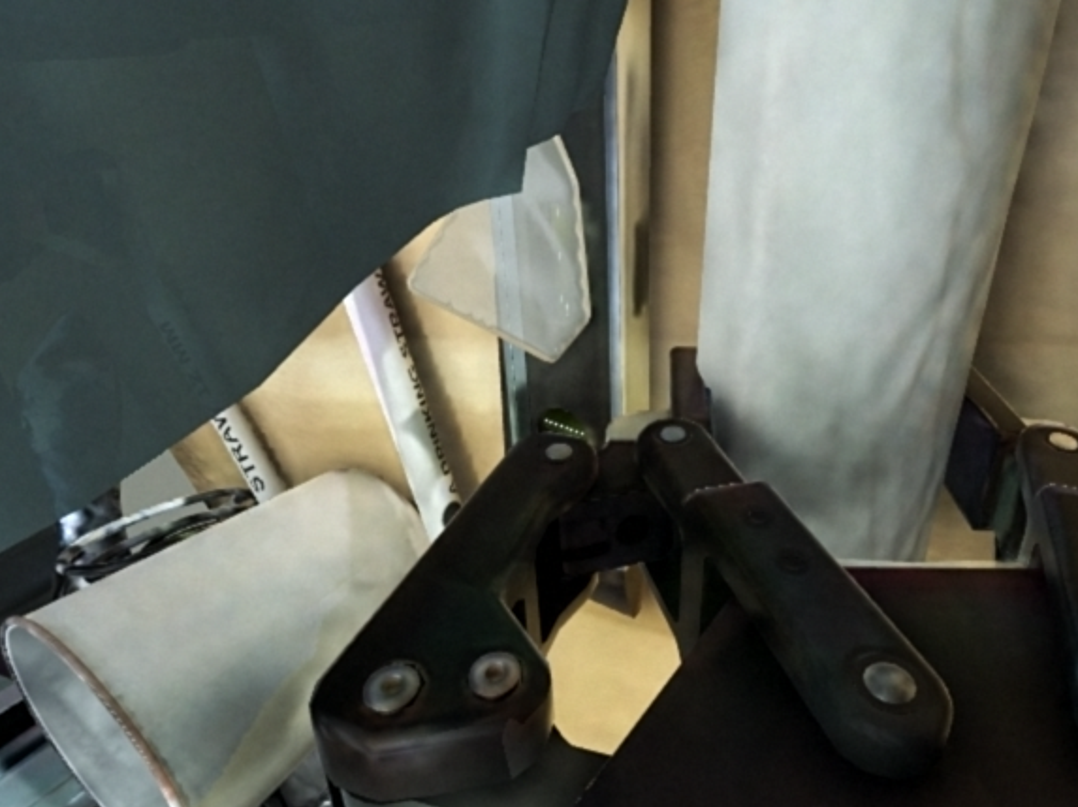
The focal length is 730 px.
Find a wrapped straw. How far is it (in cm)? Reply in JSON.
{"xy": [435, 471], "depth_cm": 24.9}
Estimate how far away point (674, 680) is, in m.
0.08
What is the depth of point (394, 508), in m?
0.28
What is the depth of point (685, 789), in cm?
6.7
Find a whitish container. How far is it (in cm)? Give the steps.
Pixel: (224, 631)
Edge pixels: (189, 538), (295, 769)
Size in the image = √((295 − 189)² + (769 − 538)²) = 254 px
Physical size ≈ 8.5 cm
Depth = focal length × physical size ÷ size in the image = 730 × 8.5 ÷ 254 = 24.4 cm
